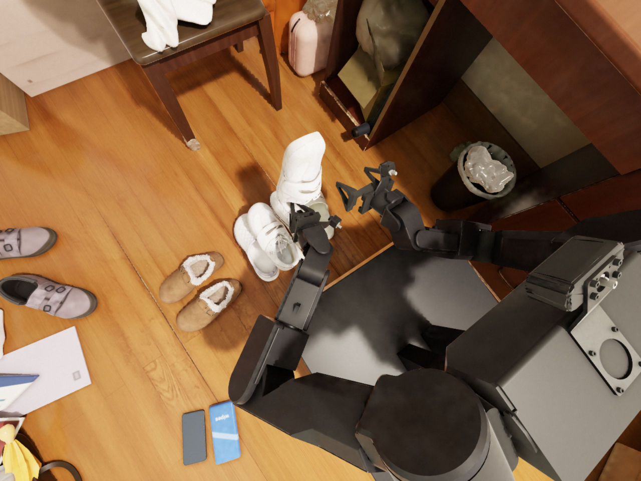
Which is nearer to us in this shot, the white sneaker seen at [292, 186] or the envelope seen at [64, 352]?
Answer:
The white sneaker.
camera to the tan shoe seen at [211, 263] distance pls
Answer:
About 855 mm.
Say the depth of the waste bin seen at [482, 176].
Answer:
About 882 mm.
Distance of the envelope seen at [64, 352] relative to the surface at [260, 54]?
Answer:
About 1409 mm.
